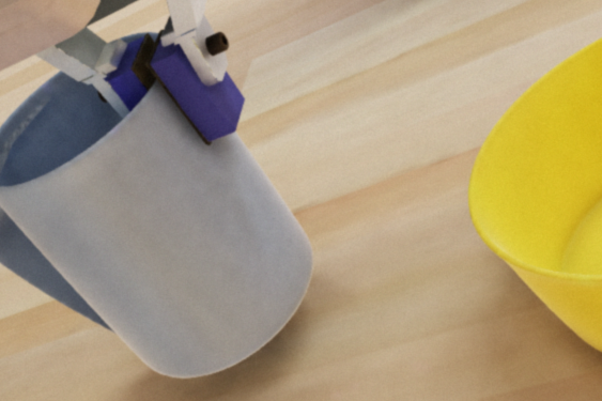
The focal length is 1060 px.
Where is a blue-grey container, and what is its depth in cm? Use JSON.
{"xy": [81, 170], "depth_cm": 32.2}
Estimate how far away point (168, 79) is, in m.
0.326
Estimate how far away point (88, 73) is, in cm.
33.2
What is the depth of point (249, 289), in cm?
36.1
